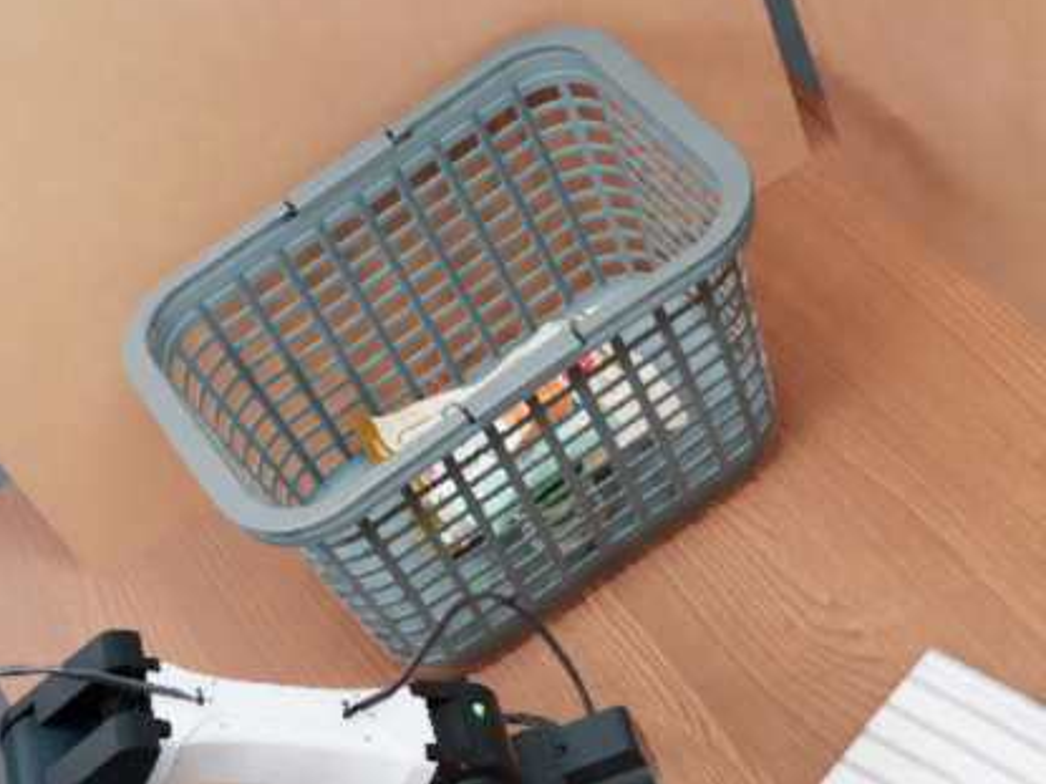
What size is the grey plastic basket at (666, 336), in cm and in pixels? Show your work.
Real size ≈ 42.5 cm
Opposite edges: (239, 528), (750, 174)
Apparent size = √((750 − 239)² + (528 − 174)²) = 622 px
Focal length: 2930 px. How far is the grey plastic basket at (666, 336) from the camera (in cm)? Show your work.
Depth = focal length × real size / apparent size = 2930 × 42.5 / 622 = 200.2 cm
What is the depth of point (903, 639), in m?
2.059
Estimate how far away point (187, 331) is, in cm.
218.8
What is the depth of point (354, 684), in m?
2.231
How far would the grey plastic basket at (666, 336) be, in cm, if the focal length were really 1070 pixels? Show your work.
Depth = focal length × real size / apparent size = 1070 × 42.5 / 622 = 73.1 cm
